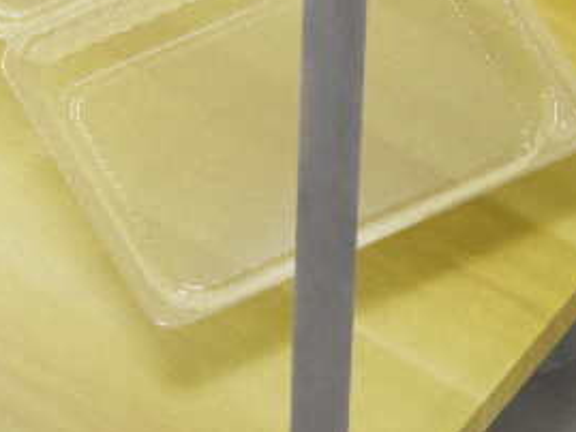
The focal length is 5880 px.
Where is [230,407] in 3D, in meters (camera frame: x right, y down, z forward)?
(-0.023, 0.075, 2.309)

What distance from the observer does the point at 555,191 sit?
2.376 m

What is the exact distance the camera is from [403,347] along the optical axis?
2328 mm

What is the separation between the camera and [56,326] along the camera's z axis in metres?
2.331

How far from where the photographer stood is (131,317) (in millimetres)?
2334

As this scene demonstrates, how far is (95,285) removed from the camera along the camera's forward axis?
7.689 ft

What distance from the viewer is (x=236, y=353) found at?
2.325 metres

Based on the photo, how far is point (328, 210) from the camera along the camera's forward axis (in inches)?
74.11

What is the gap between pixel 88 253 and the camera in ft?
7.720

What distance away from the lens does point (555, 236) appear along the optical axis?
93.00 inches
